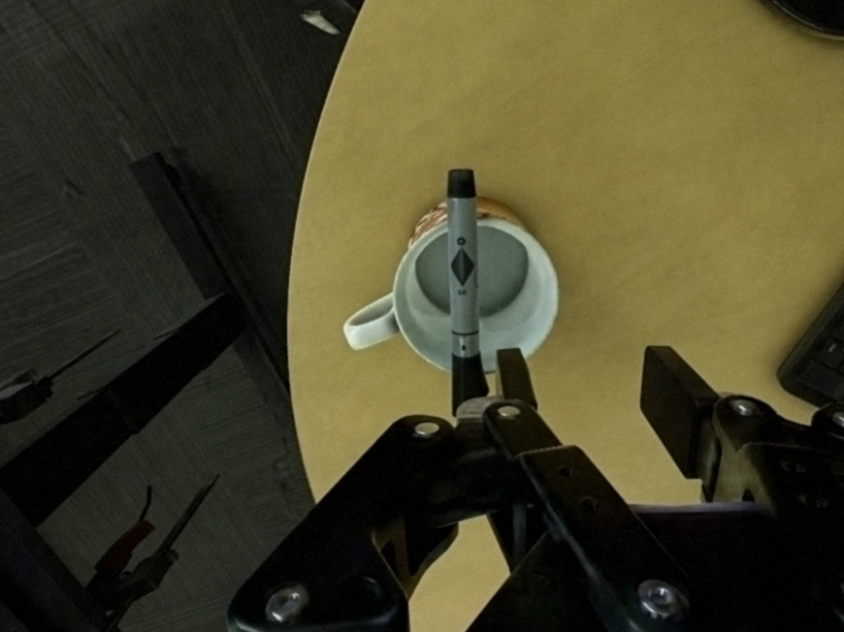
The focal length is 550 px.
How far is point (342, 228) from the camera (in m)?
0.38
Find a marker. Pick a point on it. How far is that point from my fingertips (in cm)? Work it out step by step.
Where the fingertips would meet: pixel (579, 375), depth ~ 16.7 cm
Marker: pixel (464, 327), depth ~ 29.3 cm
Forward = object depth - fingertip depth = 29.3 - 16.7 = 12.6 cm
Right of the fingertips ~ -3.3 cm
Down from the fingertips ~ -1.6 cm
Straight-line distance = sqrt(forward**2 + right**2 + down**2) = sqrt(12.6**2 + (-3.3)**2 + (-1.6)**2) = 13.1 cm
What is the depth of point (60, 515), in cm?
135.7
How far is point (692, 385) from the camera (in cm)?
13.6
